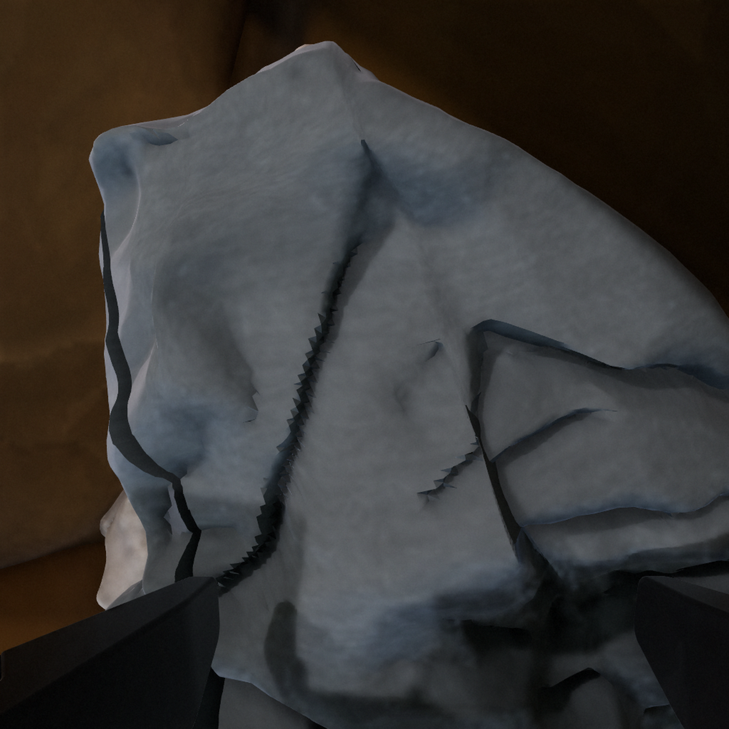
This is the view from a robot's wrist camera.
**Hey, is the hand aimed at the spot at 702,404 to within about 3.1 cm? Reply YES or NO.**
NO

**how far sideways is the spot at 446,357 from the tool tip**
0.5 cm right

**Gripper needs to go left or right to reach the spot at 700,249?**
Right

**vertical gripper-frame offset to the spot at 446,357?**
3.5 cm up

**Homework: in the wrist camera image, how far above or below the gripper axis is the spot at 700,249?**
5.2 cm up

**Along the approach direction, how far is the spot at 446,357 past the fingertips?**
Approximately 2.0 cm

**How much more forward travel do the fingers need to be level with the spot at 700,249?**
Approximately 8.4 cm

**How far in front of the end effector tip, along its axis, is the spot at 702,404?**
Approximately 2.6 cm

